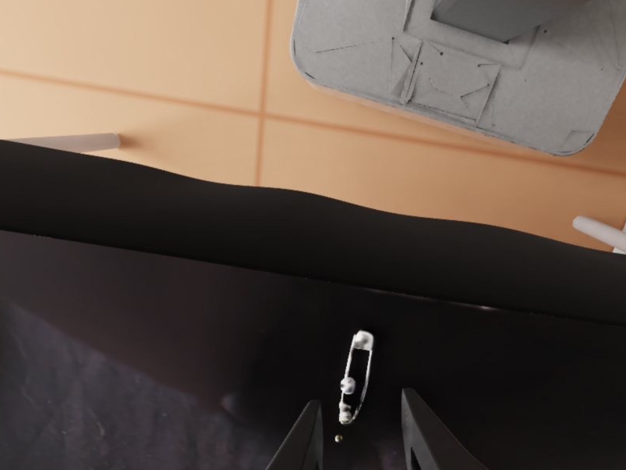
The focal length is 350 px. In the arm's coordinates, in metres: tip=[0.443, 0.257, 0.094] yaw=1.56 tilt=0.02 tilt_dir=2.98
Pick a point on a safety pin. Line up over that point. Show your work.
Safety pin: at (367, 342)
Where the gripper would land: (359, 382)
Error right in the picture ≈ 0.003 m
Error up in the picture ≈ 0.017 m
Picture right, in the arm's axes = (cos(yaw), sin(yaw)) = (cos(1.56), sin(1.56)) = (0.011, 1.000)
Picture up, in the arm's axes = (-sin(yaw), cos(yaw)) = (-1.000, 0.011)
Move = error right × picture right + error up × picture up = 0.003 × (0.011, 1.000) + 0.017 × (-1.000, 0.011) = (-0.017, 0.003) m
Goal = tip + move = (0.443, 0.257) + (-0.017, 0.003) = (0.426, 0.260) m
Length of the move = √((-0.017)² + 0.003²) = 0.017 m
Lined up before the move (within 0.02 m)? 0.017 < 0.02, so yes
